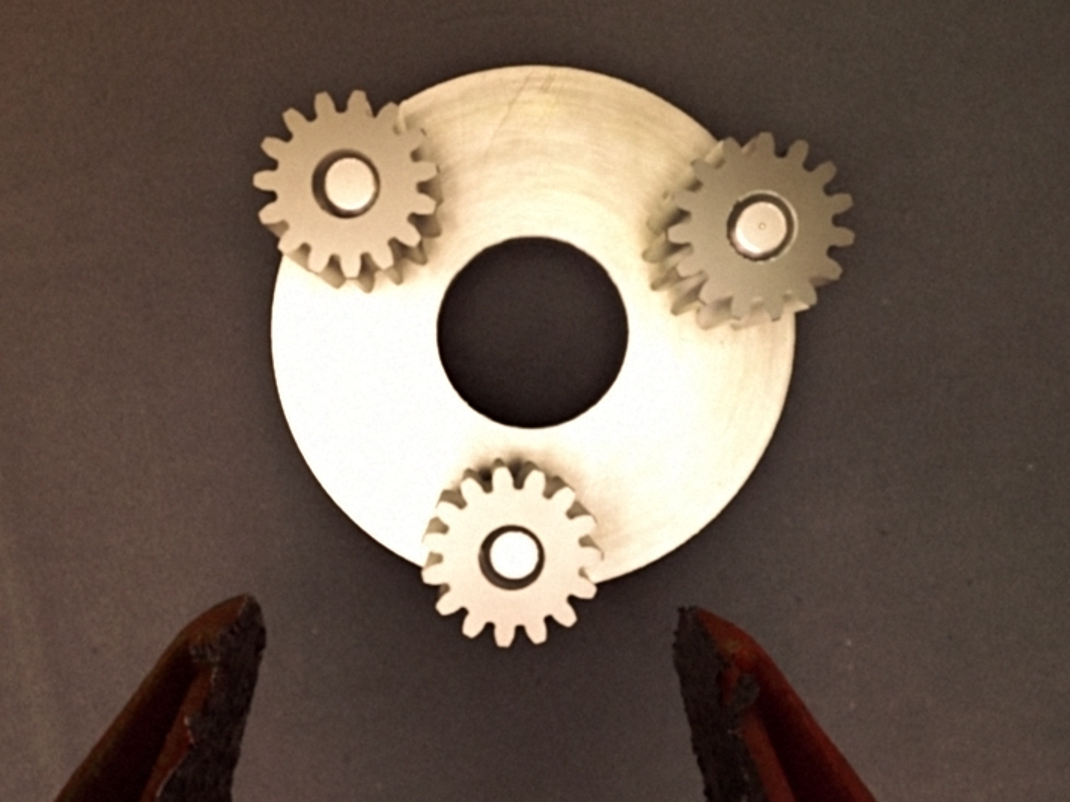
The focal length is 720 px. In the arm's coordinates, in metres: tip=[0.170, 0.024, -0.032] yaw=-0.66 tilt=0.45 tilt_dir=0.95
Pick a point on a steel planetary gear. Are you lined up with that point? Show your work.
Steel planetary gear: at (756, 288)
Going straight down, the gripper lands at: (475, 553)
Error right in the picture ≈ 0.063 m
Error up in the picture ≈ 0.060 m
Picture right, in the arm's axes = (cos(yaw), sin(yaw)) = (cos(-0.66), sin(-0.66)) = (0.790, -0.613)
Picture up, in the arm's axes = (-sin(yaw), cos(yaw)) = (0.613, 0.790)
Move = error right × picture right + error up × picture up = 0.063 × (0.790, -0.613) + 0.060 × (0.613, 0.790) = (0.087, 0.009) m
New position = tip + move = (0.170, 0.024) + (0.087, 0.009) = (0.257, 0.033) m
Distance to move = √(0.087² + 0.009²) = 0.087 m
Lined up (within 0.02 m)? 0.087 ≥ 0.02, so no
